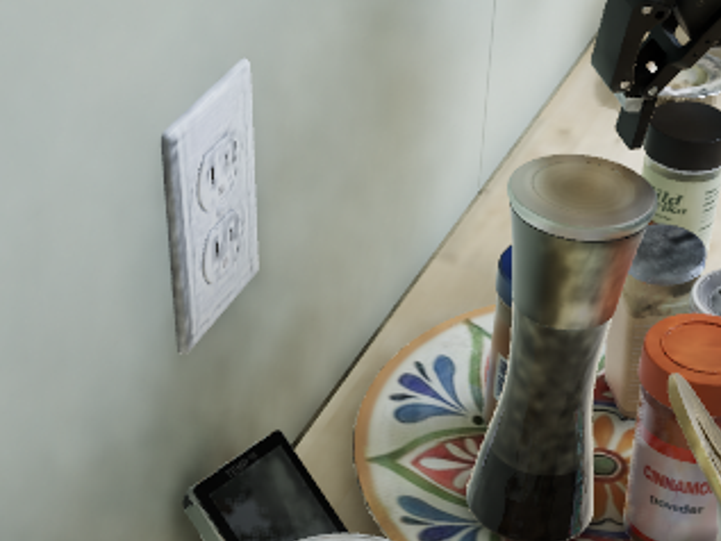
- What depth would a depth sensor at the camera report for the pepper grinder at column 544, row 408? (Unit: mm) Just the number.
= 695
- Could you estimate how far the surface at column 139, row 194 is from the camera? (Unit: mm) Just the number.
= 567
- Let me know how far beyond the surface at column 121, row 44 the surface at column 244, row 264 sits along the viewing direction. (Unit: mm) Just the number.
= 144
